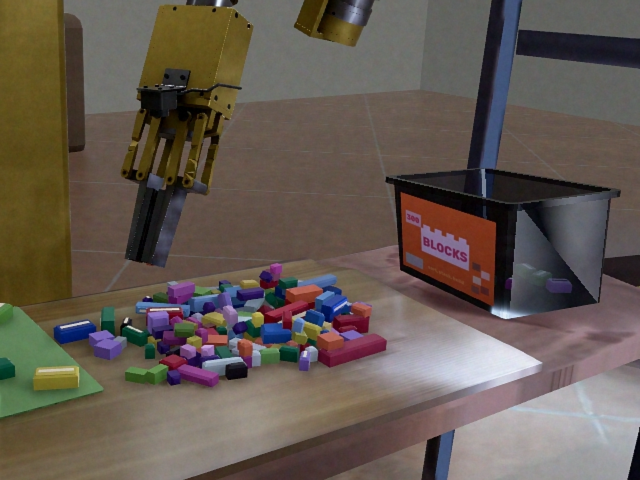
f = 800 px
the white brick at column 217, row 368 depth estimate: 64 cm
depth difference (the black plastic tub at column 477, row 230 farther than the dark green brick at column 110, row 325): 12 cm
the dark green brick at column 110, row 325 to the blue brick at column 271, row 335 straight line: 14 cm
spatial distance the black brick at column 237, row 371 to the spot at pixel column 331, row 445: 11 cm
range to the black brick at column 237, row 371: 64 cm
the blue brick at column 271, row 335 range from camera: 69 cm
